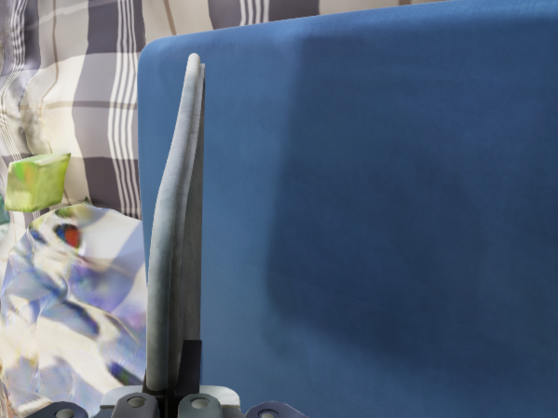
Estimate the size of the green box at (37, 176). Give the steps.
True size ≈ 9.2 cm
Opposite edges: (34, 212), (40, 154)
Apparent size = sqrt((40 - 34)^2 + (212 - 154)^2) = 58 px
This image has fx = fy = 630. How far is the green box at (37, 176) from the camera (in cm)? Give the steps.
Depth = focal length * true size / apparent size = 630 * 9.2 / 58 = 99.9 cm
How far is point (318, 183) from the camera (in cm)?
40.3
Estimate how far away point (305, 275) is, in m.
0.426
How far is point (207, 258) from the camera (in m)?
0.510
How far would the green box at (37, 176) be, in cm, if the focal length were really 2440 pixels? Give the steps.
Depth = focal length * true size / apparent size = 2440 * 9.2 / 58 = 387.0 cm
